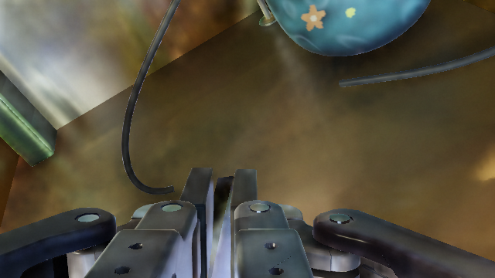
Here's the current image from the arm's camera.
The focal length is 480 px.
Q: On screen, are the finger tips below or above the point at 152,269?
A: above
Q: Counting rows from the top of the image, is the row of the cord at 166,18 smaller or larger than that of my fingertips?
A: smaller
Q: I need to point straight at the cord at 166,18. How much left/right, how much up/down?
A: left 31 millimetres, then up 60 millimetres
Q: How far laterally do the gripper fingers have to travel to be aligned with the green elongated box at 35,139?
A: left 156 millimetres
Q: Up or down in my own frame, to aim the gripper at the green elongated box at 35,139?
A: down
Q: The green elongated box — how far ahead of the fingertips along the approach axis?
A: 213 millimetres
